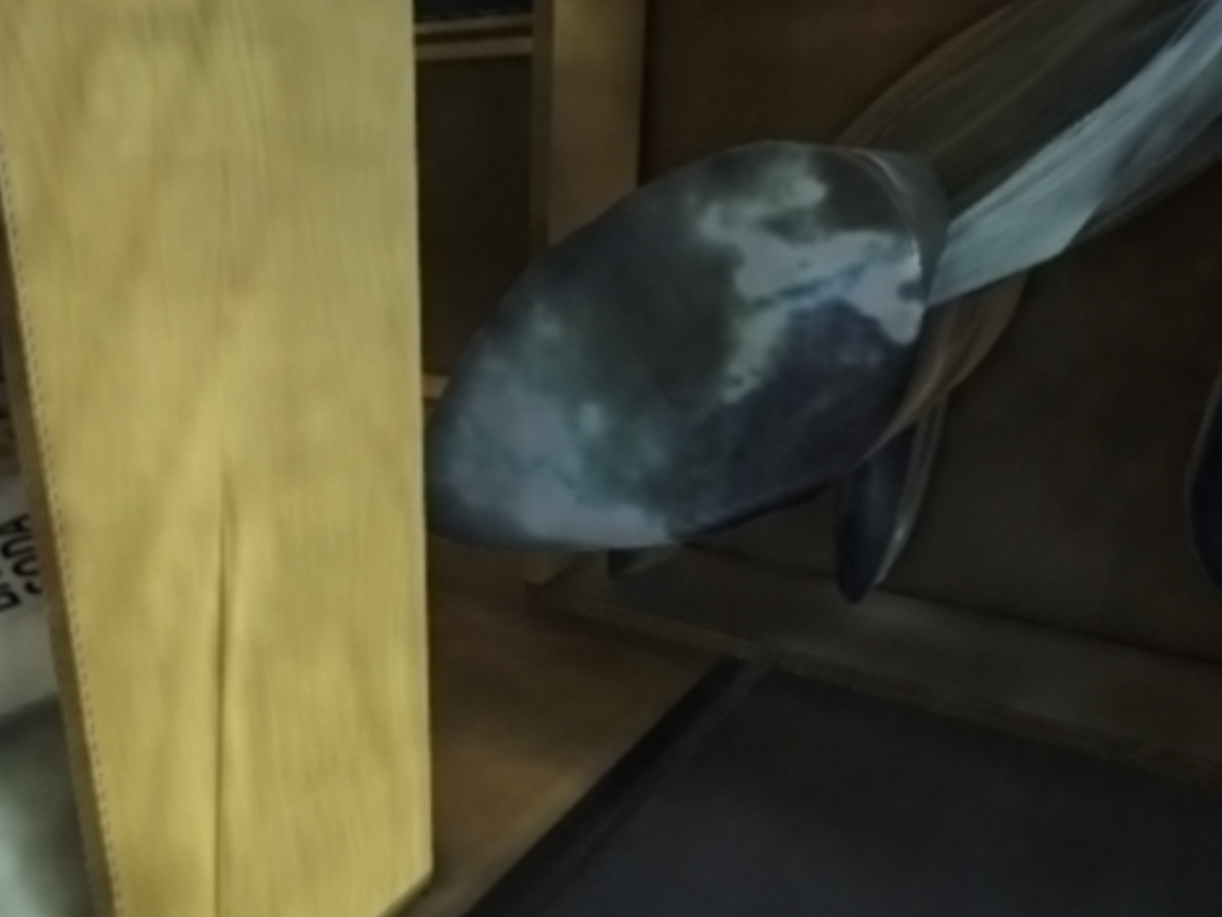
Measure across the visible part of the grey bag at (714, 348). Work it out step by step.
Physical size ≈ 19.9 cm
Opposite edges: (464, 547), (934, 174)
Size in pixels = √((934 − 464)² + (547 − 174)²) = 600 px
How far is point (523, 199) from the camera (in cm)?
93.9
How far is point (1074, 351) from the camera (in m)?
0.427
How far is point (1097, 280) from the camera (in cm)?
41.5
